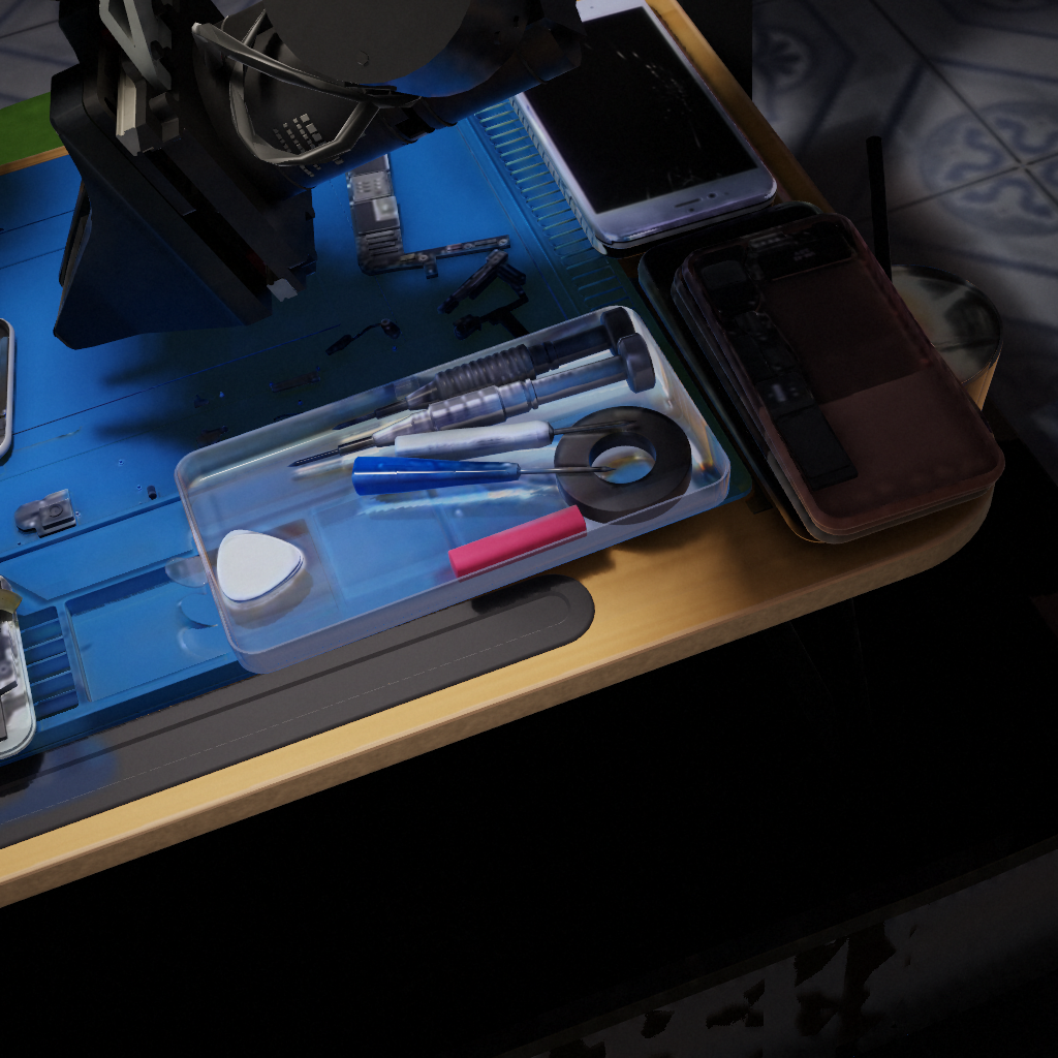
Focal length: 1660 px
> Hey, how wide's the white pry pick at pixel (267, 568)?
A) 1.3 centimetres
B) 2.7 centimetres
B) 2.7 centimetres
